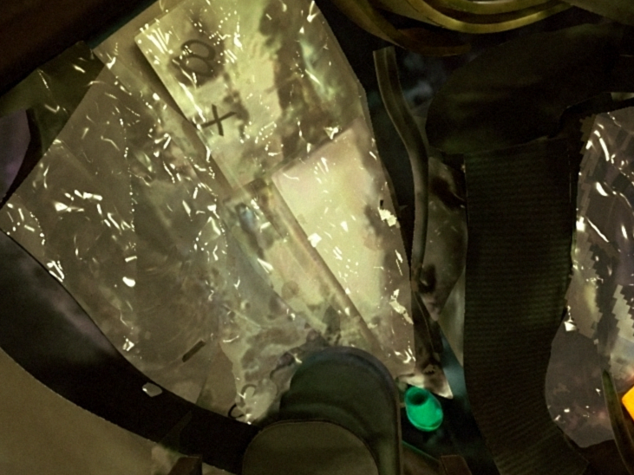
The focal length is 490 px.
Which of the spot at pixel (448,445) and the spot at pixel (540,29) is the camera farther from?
spot at pixel (448,445)
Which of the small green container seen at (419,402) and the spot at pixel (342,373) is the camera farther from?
small green container seen at (419,402)
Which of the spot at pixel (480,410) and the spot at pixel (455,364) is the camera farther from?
spot at pixel (455,364)
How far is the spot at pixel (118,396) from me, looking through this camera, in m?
0.150
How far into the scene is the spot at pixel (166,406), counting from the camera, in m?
0.161
